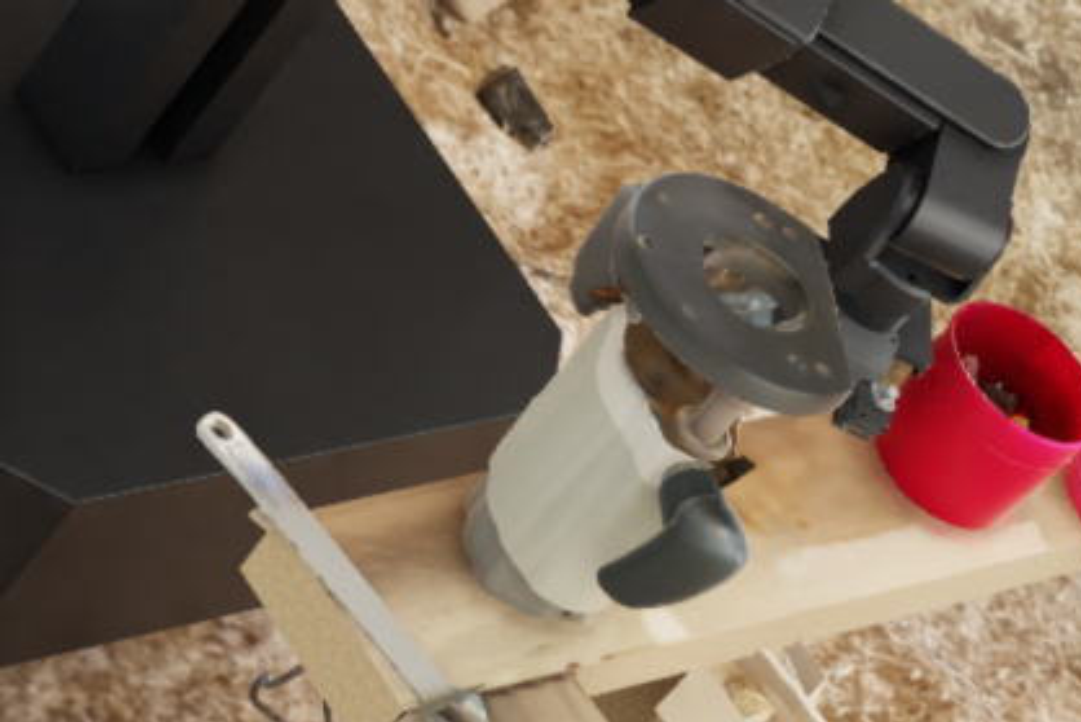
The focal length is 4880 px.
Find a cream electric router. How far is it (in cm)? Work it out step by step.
Position in the image: (609, 524)
Endpoints: (584, 613), (767, 202)
Apparent size = sqrt((767 - 584)^2 + (613 - 202)^2) = 450 px
Physical size: about 24.8 cm
Distance from the camera = focal length * physical size / apparent size = 4880 * 24.8 / 450 = 268.9 cm
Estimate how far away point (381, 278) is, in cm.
359.8
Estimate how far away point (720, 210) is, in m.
2.65
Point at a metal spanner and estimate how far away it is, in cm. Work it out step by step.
Position in the image: (360, 599)
Endpoints: (196, 427), (445, 706)
Apparent size = sqrt((445 - 196)^2 + (706 - 427)^2) = 374 px
Physical size: about 20.7 cm
Distance from the camera = focal length * physical size / apparent size = 4880 * 20.7 / 374 = 270.1 cm
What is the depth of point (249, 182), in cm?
358.1
